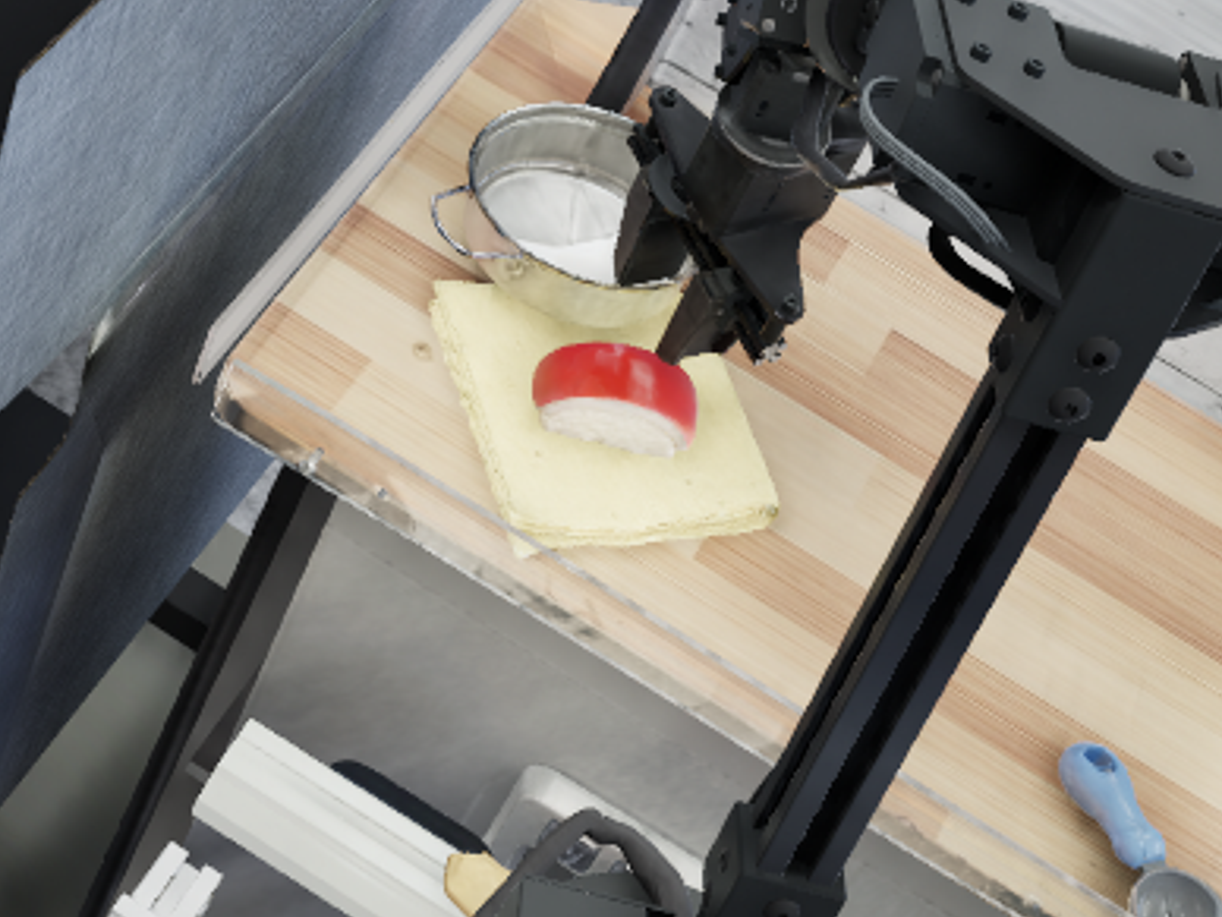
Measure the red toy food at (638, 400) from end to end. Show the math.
Real span ≈ 6.0 cm
Opposite edges: (532, 374), (698, 415)
Span in pixels = √((698 − 532)² + (415 − 374)²) = 171 px
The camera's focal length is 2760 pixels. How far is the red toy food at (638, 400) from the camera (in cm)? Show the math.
Depth = focal length × real span ÷ span in pixels = 2760 × 6.0 ÷ 171 = 96.8 cm
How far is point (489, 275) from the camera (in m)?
1.017
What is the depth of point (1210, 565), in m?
1.039
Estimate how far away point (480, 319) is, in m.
1.008
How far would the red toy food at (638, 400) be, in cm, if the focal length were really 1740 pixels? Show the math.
Depth = focal length × real span ÷ span in pixels = 1740 × 6.0 ÷ 171 = 61.1 cm
